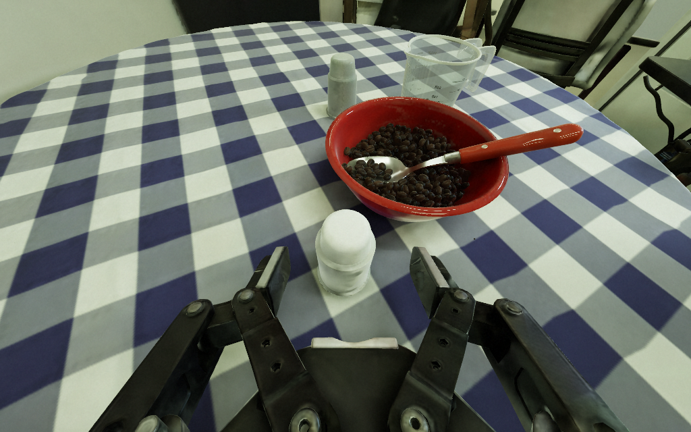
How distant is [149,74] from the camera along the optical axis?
0.369 meters

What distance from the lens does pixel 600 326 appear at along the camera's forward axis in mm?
166

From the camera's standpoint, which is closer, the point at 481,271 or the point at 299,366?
the point at 299,366

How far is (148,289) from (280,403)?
0.603ft

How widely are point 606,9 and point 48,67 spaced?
1.685 metres

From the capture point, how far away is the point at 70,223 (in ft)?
0.665

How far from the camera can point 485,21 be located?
2.850 feet

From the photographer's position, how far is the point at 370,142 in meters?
0.240

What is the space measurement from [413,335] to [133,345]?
19.8 cm

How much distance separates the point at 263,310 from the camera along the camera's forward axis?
8.8cm

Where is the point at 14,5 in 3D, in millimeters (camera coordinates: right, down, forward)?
(-639, -406, 416)

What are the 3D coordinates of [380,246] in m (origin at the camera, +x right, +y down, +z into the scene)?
(0.033, 0.028, 0.199)

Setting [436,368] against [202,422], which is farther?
[202,422]

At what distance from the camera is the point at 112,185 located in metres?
0.230

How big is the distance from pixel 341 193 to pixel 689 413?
28.9 centimetres

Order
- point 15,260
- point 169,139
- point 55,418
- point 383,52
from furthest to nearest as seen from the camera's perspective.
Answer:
1. point 383,52
2. point 169,139
3. point 15,260
4. point 55,418

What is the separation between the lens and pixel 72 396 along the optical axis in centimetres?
13.4
